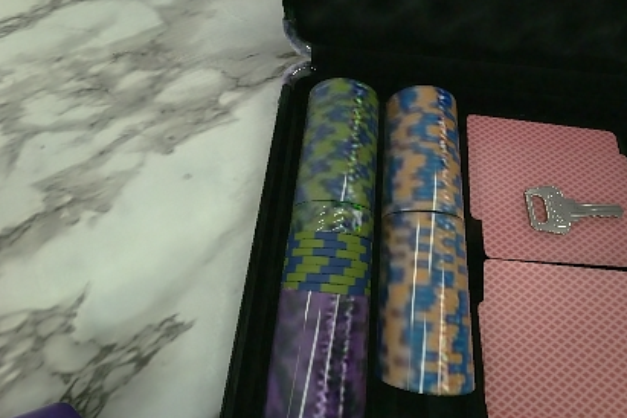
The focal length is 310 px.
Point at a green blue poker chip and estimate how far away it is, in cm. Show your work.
Pixel: (299, 258)
Edges: (285, 258), (370, 266)
Size in pixels = sqrt((370 - 285)^2 + (266 - 258)^2) = 85 px
Actual size ≈ 3.6 cm
Distance from the camera = focal length * actual size / size in pixels = 310 * 3.6 / 85 = 13.1 cm
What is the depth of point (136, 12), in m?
0.226
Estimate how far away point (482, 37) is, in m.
0.165
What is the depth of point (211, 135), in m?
0.194
